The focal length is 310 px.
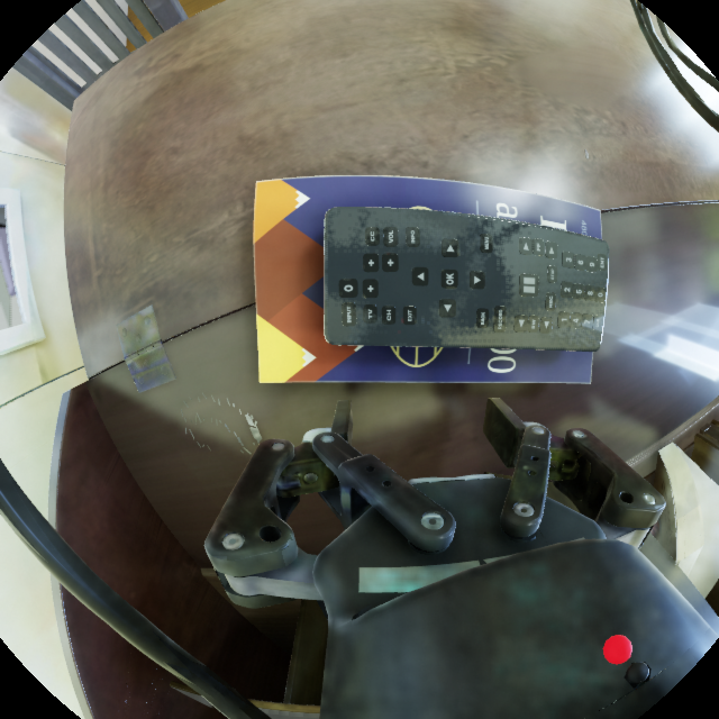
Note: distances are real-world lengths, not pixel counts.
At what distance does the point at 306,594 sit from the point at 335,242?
11.9cm

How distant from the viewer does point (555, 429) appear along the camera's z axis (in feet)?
0.65

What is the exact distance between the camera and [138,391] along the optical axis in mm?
194

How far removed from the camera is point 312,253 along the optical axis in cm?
14.1

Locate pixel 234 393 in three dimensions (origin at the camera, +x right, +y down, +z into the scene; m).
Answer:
(-0.082, 0.022, 0.193)

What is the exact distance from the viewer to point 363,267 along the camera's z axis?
0.390 ft

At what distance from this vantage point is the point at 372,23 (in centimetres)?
14.1

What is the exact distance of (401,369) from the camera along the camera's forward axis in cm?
15.7

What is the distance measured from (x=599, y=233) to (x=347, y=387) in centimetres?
17.9

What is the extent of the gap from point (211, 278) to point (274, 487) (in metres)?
0.14

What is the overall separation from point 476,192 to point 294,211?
0.09 metres

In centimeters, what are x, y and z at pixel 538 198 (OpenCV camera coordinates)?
(9.4, -8.4, 13.0)

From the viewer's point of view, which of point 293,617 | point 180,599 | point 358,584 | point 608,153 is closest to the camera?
point 358,584

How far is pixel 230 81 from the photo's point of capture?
155 millimetres

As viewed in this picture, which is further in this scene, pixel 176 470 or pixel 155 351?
pixel 176 470

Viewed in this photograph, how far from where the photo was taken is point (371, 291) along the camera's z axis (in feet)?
0.40
